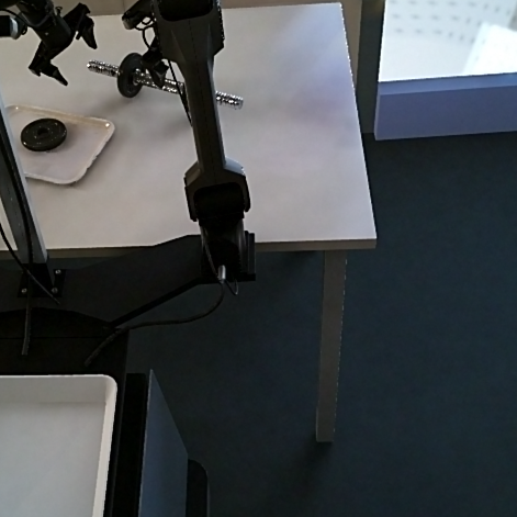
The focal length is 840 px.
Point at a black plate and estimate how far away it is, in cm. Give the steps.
Pixel: (53, 142)
Edges: (20, 134), (66, 134)
Size in pixels = 66 - 20 = 46 px
Actual size ≈ 9.3 cm
Depth = focal length · actual size / size in pixels = 840 · 9.3 / 46 = 169.8 cm
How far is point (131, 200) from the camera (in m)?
1.556
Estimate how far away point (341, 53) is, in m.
1.816
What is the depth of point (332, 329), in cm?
170.6
